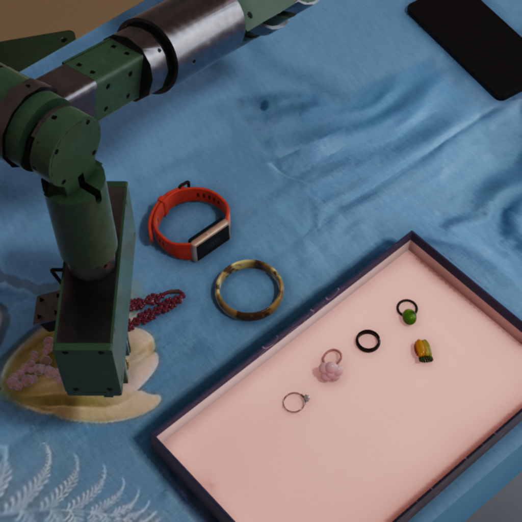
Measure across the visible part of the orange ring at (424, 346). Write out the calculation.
True span ≈ 2.2 cm
Opposite edges: (419, 339), (427, 362)
Apparent span = √((427 − 419)² + (362 − 339)²) = 24 px
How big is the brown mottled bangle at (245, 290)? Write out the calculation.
True span ≈ 6.2 cm
Opposite edges: (215, 290), (283, 290)
Apparent span = 283 − 215 = 68 px
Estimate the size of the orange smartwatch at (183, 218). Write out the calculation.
True span ≈ 7.6 cm
Opposite edges: (155, 204), (227, 240)
Apparent span = √((227 − 155)² + (240 − 204)²) = 80 px
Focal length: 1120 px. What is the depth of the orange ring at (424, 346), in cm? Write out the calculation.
Distance = focal length × true span / apparent span = 1120 × 2.2 / 24 = 102.7 cm
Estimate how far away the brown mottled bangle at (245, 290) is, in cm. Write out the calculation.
Distance = focal length × true span / apparent span = 1120 × 6.2 / 68 = 102.1 cm
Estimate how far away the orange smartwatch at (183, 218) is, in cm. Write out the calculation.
Distance = focal length × true span / apparent span = 1120 × 7.6 / 80 = 106.4 cm
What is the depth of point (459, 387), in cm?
95.7
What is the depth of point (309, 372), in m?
0.966
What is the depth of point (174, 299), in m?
1.007
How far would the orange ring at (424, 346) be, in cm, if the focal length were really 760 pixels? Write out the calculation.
Distance = focal length × true span / apparent span = 760 × 2.2 / 24 = 69.7 cm
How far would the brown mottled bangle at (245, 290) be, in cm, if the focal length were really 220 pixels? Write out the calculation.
Distance = focal length × true span / apparent span = 220 × 6.2 / 68 = 20.1 cm
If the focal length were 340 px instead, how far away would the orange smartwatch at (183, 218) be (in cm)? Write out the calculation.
Distance = focal length × true span / apparent span = 340 × 7.6 / 80 = 32.3 cm
